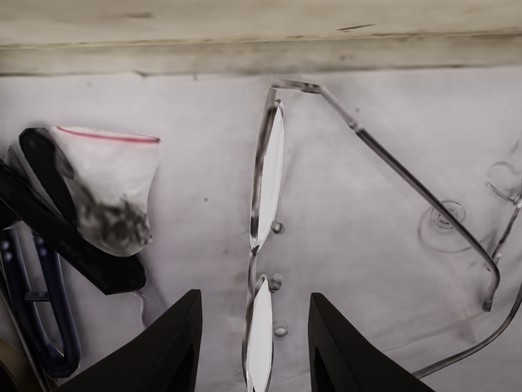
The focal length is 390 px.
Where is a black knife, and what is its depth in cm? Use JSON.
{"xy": [44, 159], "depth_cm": 15.3}
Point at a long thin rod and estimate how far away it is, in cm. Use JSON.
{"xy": [46, 387], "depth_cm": 17.4}
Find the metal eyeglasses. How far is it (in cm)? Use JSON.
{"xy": [252, 357], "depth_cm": 14.2}
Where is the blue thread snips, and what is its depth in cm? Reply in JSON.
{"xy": [9, 261], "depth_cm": 16.2}
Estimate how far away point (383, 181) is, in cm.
16.1
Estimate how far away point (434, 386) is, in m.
0.187
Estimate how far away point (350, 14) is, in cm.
10.4
